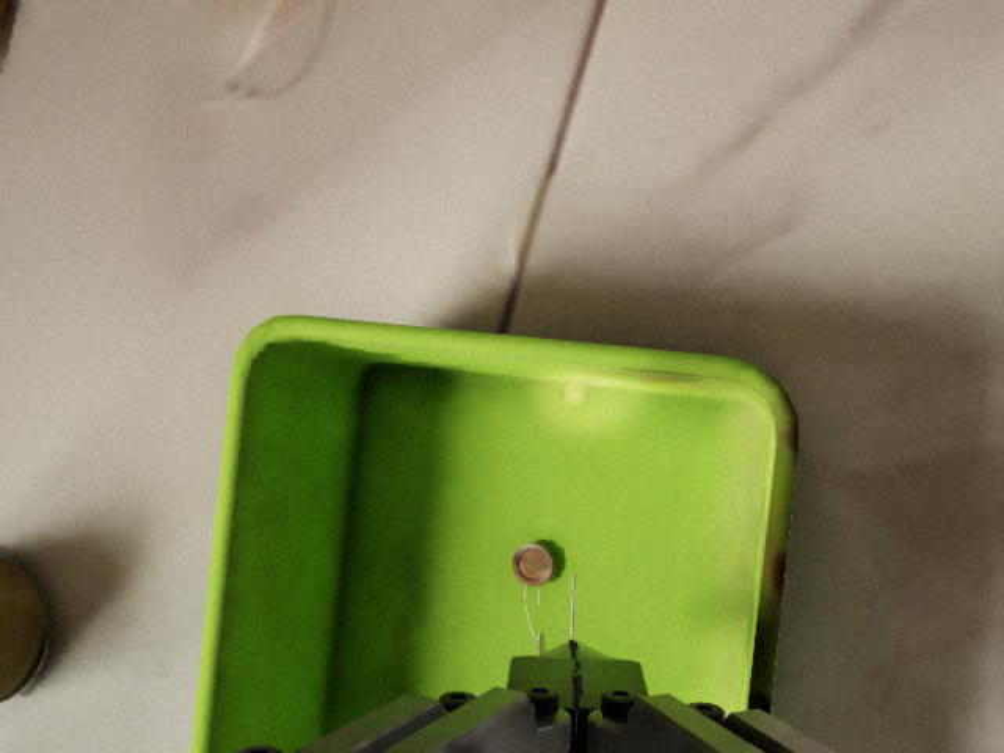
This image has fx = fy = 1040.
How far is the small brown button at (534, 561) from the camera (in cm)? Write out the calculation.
Actual size ≈ 1.1 cm
Edges: (534, 542), (534, 586)
Apparent size = 586 - 542 = 44 px
Distance from the camera = focal length × actual size / apparent size = 1040 × 1.1 / 44 = 26.0 cm
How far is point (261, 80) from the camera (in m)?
0.293
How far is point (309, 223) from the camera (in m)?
0.287
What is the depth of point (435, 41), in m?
0.277
